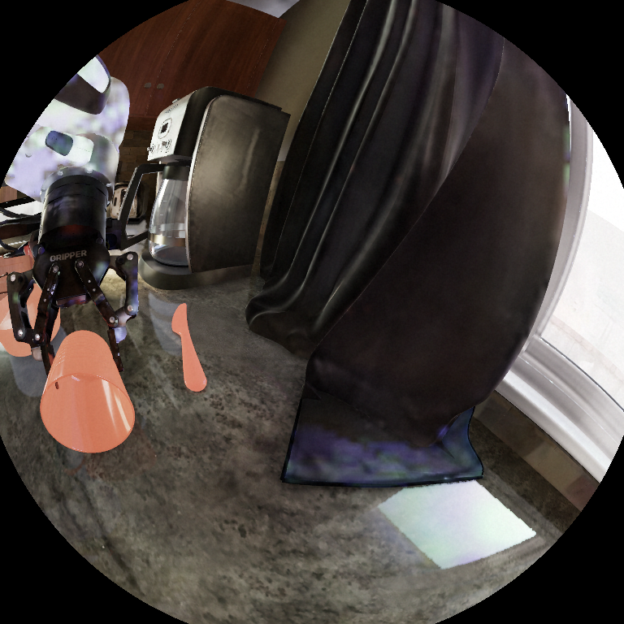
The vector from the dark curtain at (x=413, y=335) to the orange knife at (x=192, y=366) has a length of 20.8 cm.
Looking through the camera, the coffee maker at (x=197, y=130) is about 24.4 cm away.
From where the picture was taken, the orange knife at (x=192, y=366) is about 21.0 cm away.
